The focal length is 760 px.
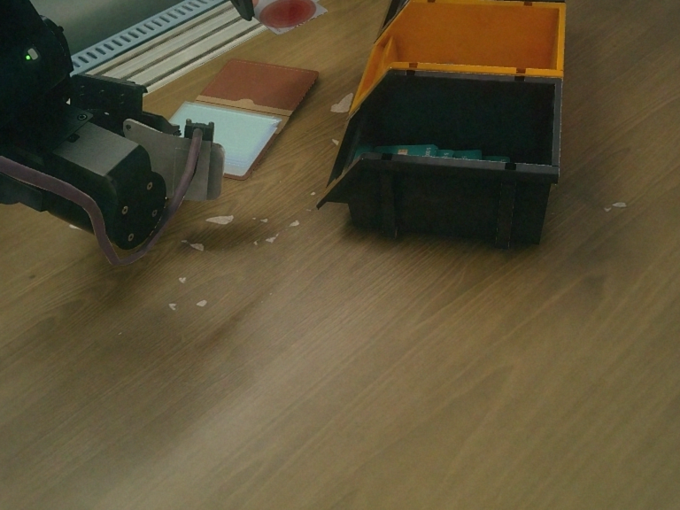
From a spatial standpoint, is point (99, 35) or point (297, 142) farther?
point (99, 35)

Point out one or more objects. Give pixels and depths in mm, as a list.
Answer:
- black bin (428, 203): 577 mm
- yellow bin (505, 51): 717 mm

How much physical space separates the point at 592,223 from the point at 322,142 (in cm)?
25.1

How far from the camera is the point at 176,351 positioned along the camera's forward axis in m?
0.54

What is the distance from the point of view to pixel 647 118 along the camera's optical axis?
0.68m

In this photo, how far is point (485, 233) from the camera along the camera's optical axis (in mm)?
588

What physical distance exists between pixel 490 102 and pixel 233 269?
25.0 cm

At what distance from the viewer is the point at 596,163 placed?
64.6 centimetres

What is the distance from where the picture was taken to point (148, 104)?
763 mm

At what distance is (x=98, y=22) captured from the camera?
0.89 m

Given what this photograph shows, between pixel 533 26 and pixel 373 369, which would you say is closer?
pixel 373 369

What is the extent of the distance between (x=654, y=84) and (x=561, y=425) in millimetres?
396

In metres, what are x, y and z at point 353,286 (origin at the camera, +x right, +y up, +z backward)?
(0.010, -0.024, -0.570)

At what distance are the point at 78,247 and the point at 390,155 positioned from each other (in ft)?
0.89

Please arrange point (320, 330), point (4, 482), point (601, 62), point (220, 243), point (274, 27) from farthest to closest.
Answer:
point (601, 62), point (274, 27), point (220, 243), point (320, 330), point (4, 482)

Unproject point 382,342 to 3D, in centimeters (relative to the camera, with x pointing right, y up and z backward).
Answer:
(3.0, -6.1, -53.1)

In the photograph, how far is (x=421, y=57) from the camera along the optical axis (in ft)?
2.43

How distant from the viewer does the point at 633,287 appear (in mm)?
548
